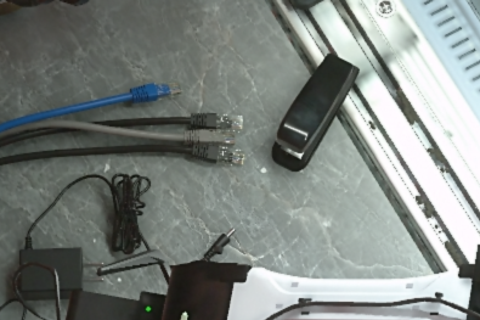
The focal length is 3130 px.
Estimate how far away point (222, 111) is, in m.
2.536
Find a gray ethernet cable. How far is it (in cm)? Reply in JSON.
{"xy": [226, 138], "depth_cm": 252.0}
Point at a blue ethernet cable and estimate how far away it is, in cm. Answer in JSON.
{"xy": [150, 93], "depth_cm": 252.2}
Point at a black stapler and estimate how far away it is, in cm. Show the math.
Position in the image: (299, 121)
Edge pixels: (281, 166), (342, 59)
Size in pixels = √((342 − 281)² + (166 − 59)²) = 123 px
Physical size ≈ 10.0 cm
Distance from the camera = focal length × physical size / size in pixels = 3130 × 10.0 / 123 = 254.5 cm
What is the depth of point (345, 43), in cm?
255.8
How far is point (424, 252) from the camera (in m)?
2.531
